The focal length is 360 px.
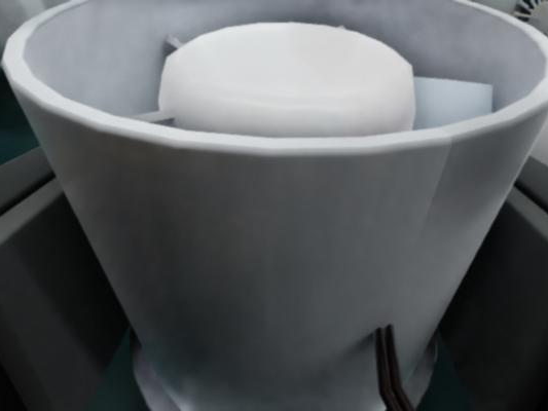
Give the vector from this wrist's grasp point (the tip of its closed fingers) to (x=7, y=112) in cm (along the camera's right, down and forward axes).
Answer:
(-13.0, -4.4, 11.2)

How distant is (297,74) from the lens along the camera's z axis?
0.110 feet

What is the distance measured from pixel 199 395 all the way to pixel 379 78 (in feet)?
0.133

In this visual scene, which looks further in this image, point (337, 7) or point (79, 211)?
point (337, 7)

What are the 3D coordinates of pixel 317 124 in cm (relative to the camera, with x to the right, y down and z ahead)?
(0.4, -0.7, 3.0)

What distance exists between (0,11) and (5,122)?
0.183 feet

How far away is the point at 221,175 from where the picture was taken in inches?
0.77

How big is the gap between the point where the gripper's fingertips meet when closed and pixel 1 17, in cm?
13.7

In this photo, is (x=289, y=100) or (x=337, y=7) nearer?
(x=289, y=100)

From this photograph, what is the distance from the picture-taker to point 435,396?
7.8cm

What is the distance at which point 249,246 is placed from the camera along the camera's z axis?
23 mm

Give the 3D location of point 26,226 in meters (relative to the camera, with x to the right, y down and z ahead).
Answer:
(-0.024, 0.002, 0.036)

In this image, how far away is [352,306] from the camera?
28 mm

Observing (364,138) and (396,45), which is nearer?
(364,138)

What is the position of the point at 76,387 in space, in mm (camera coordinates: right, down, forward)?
(-24, 22, 45)

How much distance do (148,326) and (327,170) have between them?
28 mm

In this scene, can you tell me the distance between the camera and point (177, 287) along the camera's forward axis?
28 mm

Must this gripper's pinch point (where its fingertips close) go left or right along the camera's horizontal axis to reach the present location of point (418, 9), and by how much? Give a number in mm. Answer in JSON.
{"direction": "right", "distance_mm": 18}

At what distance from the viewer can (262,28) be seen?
4.5 centimetres

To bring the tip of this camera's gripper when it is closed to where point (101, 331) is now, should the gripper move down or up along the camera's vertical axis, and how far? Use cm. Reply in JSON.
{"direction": "down", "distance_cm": 1.8}

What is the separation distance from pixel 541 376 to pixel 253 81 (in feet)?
0.134

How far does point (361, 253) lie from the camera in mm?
24

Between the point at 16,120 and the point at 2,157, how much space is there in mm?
32

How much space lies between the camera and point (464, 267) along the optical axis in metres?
0.033
